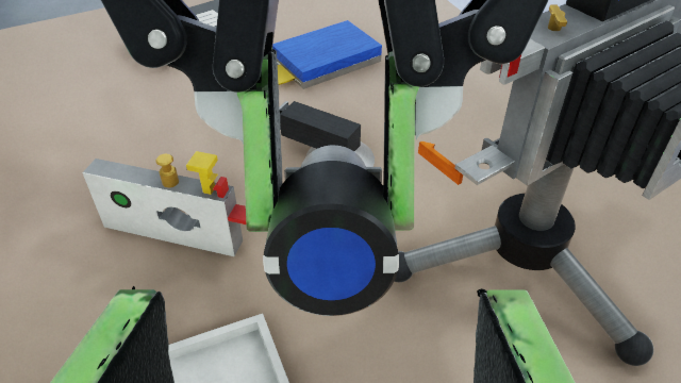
1. Which way, and how far, should the hand shift sideways to be centered on the grey rectangular plate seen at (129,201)? Roughly is fine.
Left by 0.14 m.
2. Which way, and how far, should the hand shift sideways to be centered on pixel (626,68)? Roughly is fine.
Right by 0.13 m.
3. Which way, and how far, should the hand shift sideways to be centered on pixel (20,326)? Roughly is fine.
Left by 0.20 m.
4. Which way, and how far, should the hand shift sideways to be centered on pixel (63,211)? Roughly is fine.
Left by 0.21 m.
5. how much the gripper must go left-right, up-down and front-back for touching the lens? Roughly is fine.
Right by 0.00 m, up by 0.01 m, forward by 0.03 m.
6. I'd like to know the vertical offset, gripper frame, from my fingers' line to pixel (626,68). Roughly is fine.
Up by 0.03 m.
